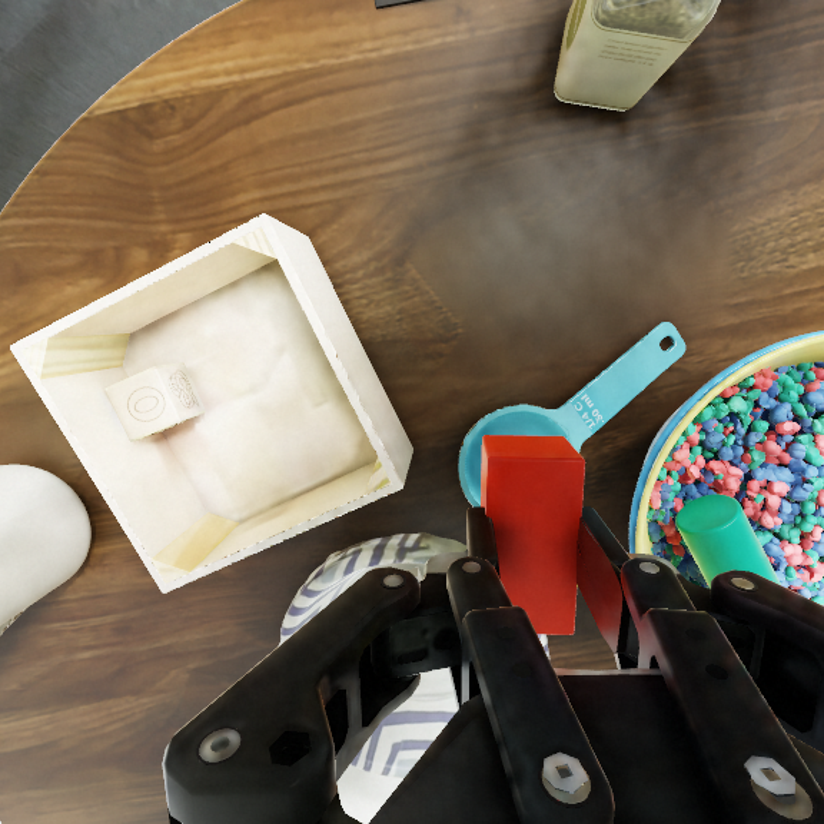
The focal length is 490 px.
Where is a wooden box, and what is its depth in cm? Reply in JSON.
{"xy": [283, 382], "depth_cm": 27.6}
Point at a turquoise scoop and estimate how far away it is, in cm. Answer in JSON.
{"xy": [647, 365], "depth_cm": 26.2}
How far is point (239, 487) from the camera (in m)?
0.288
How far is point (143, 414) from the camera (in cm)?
25.2
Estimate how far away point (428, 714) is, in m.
0.305
